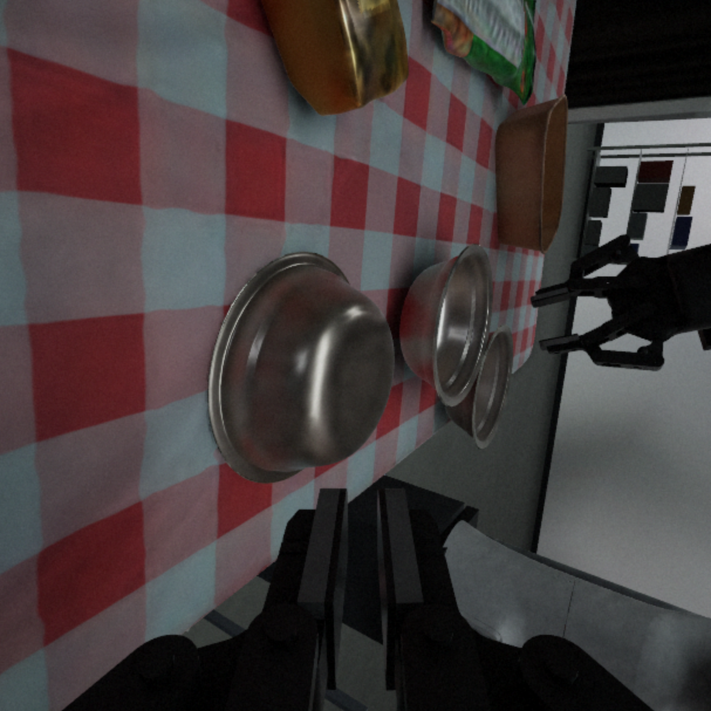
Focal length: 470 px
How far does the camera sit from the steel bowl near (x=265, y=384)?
About 22.0 cm
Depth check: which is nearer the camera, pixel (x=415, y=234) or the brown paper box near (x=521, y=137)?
Pixel (x=415, y=234)
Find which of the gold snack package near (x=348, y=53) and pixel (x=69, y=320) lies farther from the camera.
The gold snack package near (x=348, y=53)
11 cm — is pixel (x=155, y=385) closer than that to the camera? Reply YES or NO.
NO
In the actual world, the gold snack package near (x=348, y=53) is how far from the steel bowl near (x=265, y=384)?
About 14.9 cm
